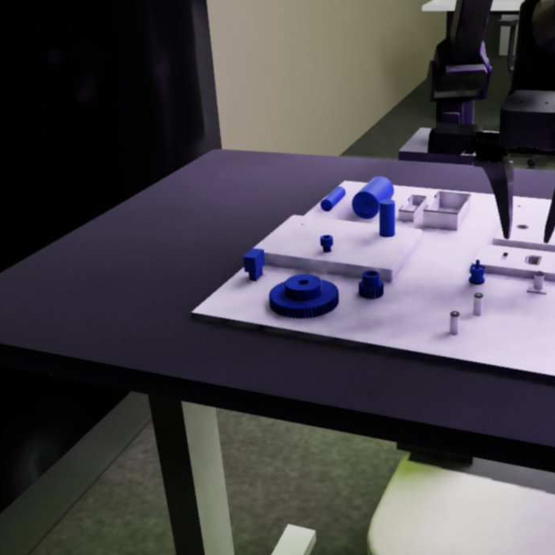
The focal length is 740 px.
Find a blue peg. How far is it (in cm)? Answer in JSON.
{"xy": [387, 210], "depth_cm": 74.9}
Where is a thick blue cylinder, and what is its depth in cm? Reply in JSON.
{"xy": [372, 190], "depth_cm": 83.9}
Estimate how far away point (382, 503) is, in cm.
124.9
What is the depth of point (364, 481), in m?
1.728
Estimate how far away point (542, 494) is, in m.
1.252
